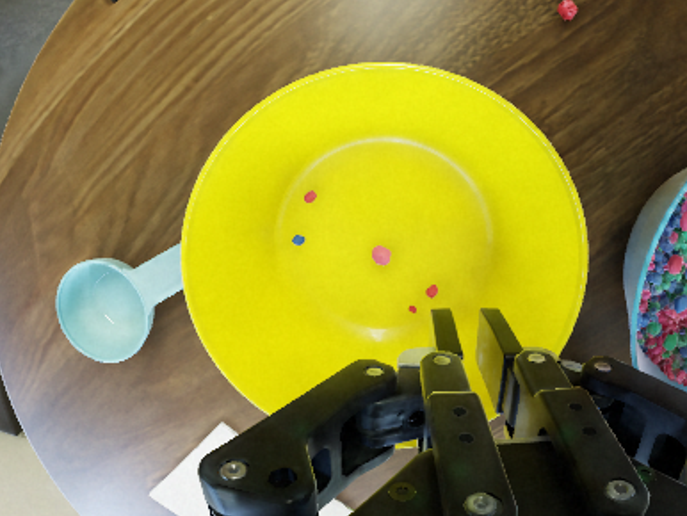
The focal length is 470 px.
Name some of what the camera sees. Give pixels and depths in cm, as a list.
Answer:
- light blue scoop (100,296): 26.9 cm

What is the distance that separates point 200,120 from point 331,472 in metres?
0.199

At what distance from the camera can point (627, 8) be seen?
0.648 ft

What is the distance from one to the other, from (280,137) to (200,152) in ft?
0.225

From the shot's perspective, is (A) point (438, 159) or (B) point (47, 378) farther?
(B) point (47, 378)

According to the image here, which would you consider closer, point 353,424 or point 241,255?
point 353,424

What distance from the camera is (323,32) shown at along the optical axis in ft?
0.717

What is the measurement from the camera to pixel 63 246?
26.7 cm

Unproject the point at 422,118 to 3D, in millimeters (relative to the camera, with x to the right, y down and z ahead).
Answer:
(35, -63, 201)

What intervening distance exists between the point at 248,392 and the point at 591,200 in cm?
20.9

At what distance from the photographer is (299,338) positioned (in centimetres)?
24.6

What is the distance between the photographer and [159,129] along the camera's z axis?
0.240 metres

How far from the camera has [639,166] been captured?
0.225 m

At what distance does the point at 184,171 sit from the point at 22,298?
0.167 meters

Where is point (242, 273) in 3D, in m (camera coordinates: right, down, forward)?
(-0.050, 0.007, 0.226)

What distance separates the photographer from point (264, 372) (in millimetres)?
221

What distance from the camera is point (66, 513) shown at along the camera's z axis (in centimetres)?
82.5
